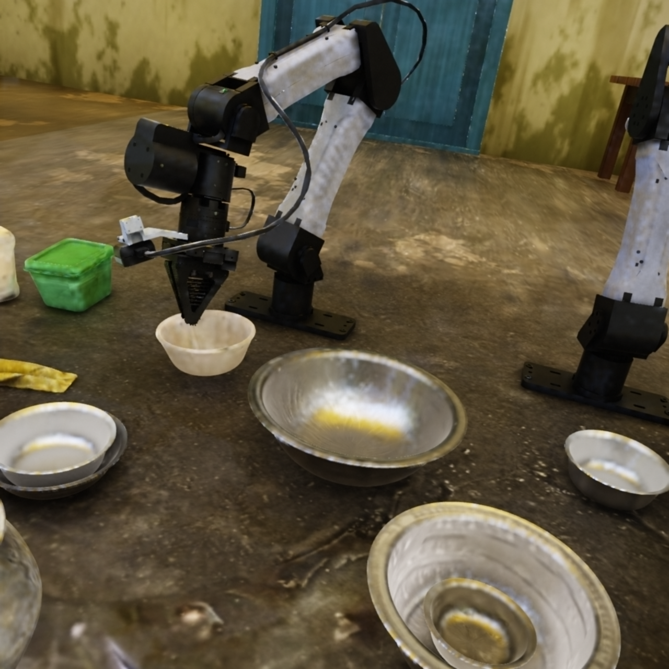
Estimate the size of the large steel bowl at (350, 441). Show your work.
Real size ≈ 21.1 cm
Opposite edges: (247, 396), (462, 439)
Size in the image = √((462 - 247)² + (439 - 396)²) = 219 px
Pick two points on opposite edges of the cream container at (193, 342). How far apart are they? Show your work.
Real size ≈ 9.8 cm
Opposite edges: (161, 342), (249, 342)
Size in the image = 249 - 161 = 88 px
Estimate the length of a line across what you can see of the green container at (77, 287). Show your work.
Real size ≈ 10.2 cm
Opposite edges: (40, 294), (111, 281)
Size in the image = √((111 - 40)² + (294 - 281)²) = 72 px
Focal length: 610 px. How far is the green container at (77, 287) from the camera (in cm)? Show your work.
Distance from the camera = focal length × real size / size in the image = 610 × 10.2 / 72 = 86.4 cm
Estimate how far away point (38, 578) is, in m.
0.389
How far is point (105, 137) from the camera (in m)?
2.125
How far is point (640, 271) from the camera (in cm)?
75.3
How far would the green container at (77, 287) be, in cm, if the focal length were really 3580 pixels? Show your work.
Distance from the camera = focal length × real size / size in the image = 3580 × 10.2 / 72 = 507.2 cm
